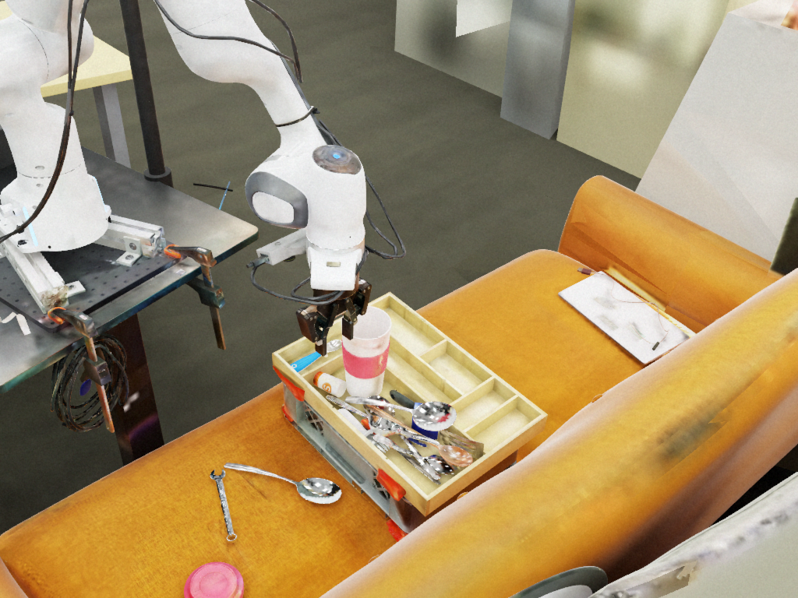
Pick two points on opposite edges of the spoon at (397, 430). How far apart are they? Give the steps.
Actual size ≈ 13.0 cm
Endpoints: (368, 422), (437, 441)
Size in pixels = √((437 - 368)² + (441 - 422)²) = 72 px
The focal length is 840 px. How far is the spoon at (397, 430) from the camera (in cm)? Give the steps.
Depth = focal length · actual size / size in pixels = 840 · 13.0 / 72 = 151.7 cm
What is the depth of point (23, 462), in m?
2.152
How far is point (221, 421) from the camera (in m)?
1.710
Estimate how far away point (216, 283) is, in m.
2.785
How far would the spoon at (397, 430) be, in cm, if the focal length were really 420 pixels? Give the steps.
Depth = focal length · actual size / size in pixels = 420 · 13.0 / 72 = 75.8 cm
